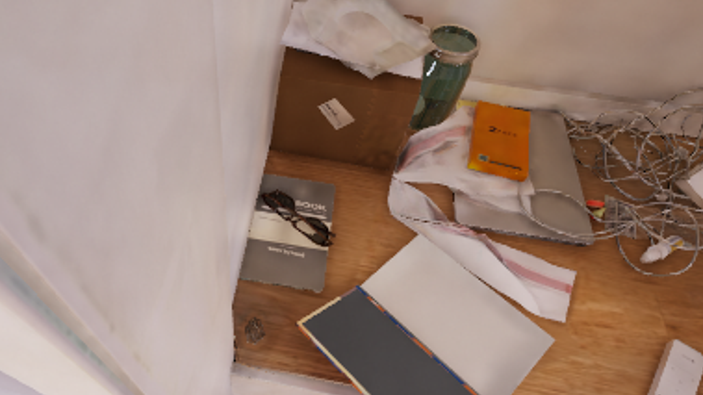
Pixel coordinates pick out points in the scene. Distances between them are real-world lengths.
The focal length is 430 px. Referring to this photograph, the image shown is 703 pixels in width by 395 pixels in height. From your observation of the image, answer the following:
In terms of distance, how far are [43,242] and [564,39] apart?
3.064ft

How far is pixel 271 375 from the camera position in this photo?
551 millimetres

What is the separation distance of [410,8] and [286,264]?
1.651 feet

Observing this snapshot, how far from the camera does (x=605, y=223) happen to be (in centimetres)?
82.7

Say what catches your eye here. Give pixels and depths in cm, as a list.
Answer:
- grey laptop [562, 210]: 80.9 cm
- tangled white cables [590, 127]: 93.0 cm
- crumpled white sheet [524, 275]: 70.9 cm
- cardboard box [308, 88]: 68.0 cm
- grey booklet [273, 247]: 65.9 cm
- book [403, 325]: 59.7 cm

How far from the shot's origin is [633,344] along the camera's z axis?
0.69 m

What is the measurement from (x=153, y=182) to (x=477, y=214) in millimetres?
675

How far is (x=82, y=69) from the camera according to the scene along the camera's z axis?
0.10 meters

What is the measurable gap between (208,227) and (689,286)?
796mm

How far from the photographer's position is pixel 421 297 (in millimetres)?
633

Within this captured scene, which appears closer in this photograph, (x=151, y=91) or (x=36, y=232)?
(x=36, y=232)

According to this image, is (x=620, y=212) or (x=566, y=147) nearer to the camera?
(x=620, y=212)

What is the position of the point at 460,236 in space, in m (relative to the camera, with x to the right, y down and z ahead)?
(0.154, 0.066, 0.710)

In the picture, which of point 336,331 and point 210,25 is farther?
point 336,331

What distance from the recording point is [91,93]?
0.329 feet

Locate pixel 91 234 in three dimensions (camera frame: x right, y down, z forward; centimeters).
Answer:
(-7.6, 1.0, 11.0)

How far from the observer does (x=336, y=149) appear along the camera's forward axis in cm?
77.6

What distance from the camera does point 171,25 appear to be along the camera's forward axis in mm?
146
